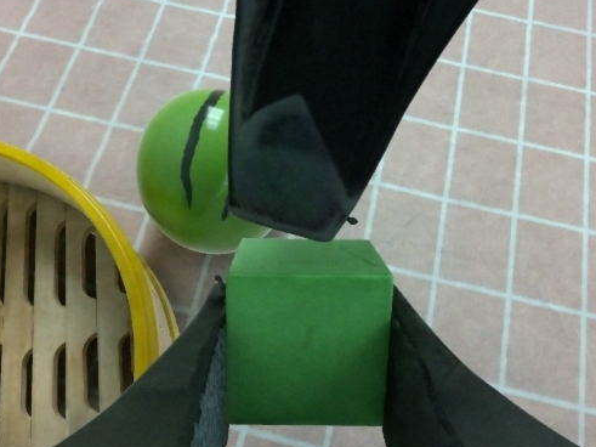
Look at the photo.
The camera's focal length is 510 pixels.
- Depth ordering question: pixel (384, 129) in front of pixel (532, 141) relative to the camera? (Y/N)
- Y
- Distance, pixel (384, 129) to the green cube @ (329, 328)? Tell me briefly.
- About 4.3 centimeters apart.
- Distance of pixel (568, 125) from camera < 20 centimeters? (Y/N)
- N
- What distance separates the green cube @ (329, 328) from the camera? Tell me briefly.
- 10.7 centimeters from the camera.
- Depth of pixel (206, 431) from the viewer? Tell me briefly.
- Around 8.5 centimeters.
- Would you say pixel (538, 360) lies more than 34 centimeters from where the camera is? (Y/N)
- N
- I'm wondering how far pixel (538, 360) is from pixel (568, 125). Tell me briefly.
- I'd say 14.5 centimeters.
